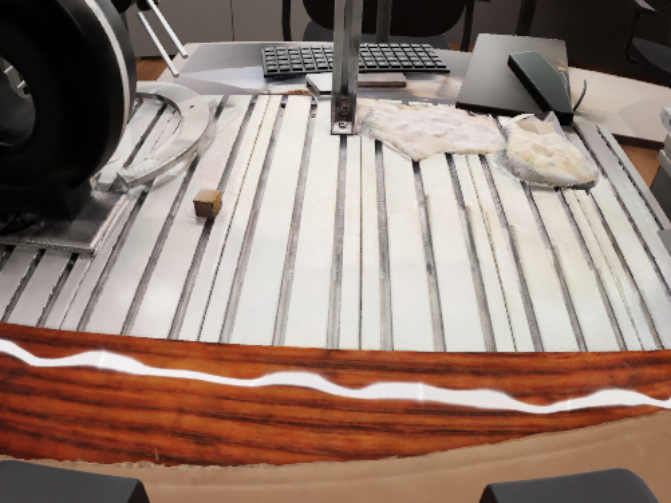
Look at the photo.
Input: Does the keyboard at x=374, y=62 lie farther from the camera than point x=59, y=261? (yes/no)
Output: Yes.
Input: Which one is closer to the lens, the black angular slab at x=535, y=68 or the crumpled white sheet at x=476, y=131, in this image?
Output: crumpled white sheet
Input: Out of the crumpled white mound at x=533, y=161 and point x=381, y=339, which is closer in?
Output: point x=381, y=339
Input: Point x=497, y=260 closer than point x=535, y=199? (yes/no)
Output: Yes.
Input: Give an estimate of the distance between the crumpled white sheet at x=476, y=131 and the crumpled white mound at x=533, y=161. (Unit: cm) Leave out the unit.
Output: 9.3
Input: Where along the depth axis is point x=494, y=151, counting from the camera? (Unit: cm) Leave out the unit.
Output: 56.2
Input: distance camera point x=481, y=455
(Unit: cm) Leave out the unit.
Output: 29.2
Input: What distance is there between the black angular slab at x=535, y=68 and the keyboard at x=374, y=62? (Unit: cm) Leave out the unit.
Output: 24.6
